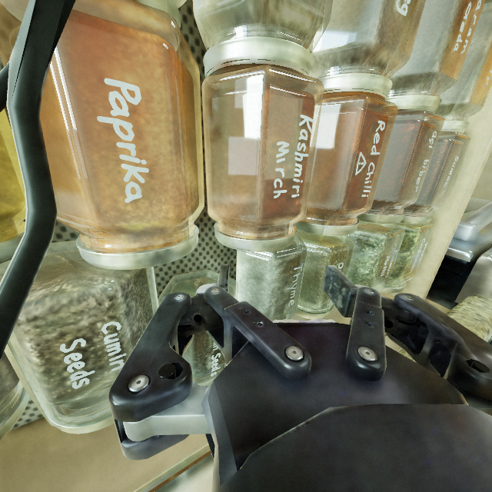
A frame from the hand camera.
Determine the axial distance between the fingertips and the spot at pixel x=412, y=290. No need to be exact.
=> 11 cm
If the hand keeps moving straight where it points, how far until the fingertips are level with the spot at pixel x=467, y=202? No need to be exact.
=> 9 cm
Does the end effector need a leftward or rightward shift to align with the spot at pixel x=412, y=290?
=> Right
